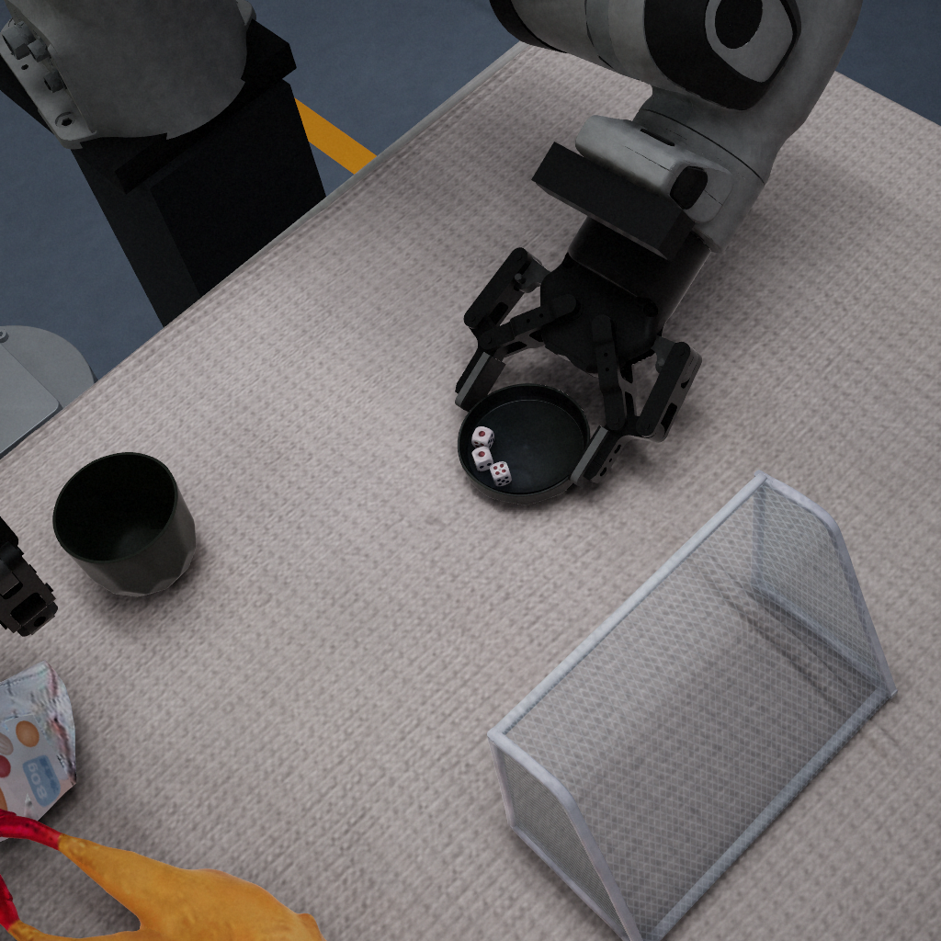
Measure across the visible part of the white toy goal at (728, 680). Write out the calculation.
True size ~ 22.0 cm
Edge pixels: (546, 863), (850, 559)
Apparent size = sqrt((850 - 546)**2 + (863 - 559)**2) = 430 px
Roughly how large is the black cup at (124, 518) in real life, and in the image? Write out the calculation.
True size ~ 8.7 cm
Edge pixels: (79, 469), (179, 577)
Apparent size = sqrt((179 - 79)**2 + (577 - 469)**2) = 147 px
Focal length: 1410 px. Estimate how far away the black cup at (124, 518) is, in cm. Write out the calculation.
Distance = focal length * true size / apparent size = 1410 * 8.7 / 147 = 83.4 cm
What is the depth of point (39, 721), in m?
0.803
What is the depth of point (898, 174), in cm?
96.5
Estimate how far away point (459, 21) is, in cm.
218.2
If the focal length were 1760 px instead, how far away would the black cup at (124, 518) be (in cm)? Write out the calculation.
Distance = focal length * true size / apparent size = 1760 * 8.7 / 147 = 104.2 cm
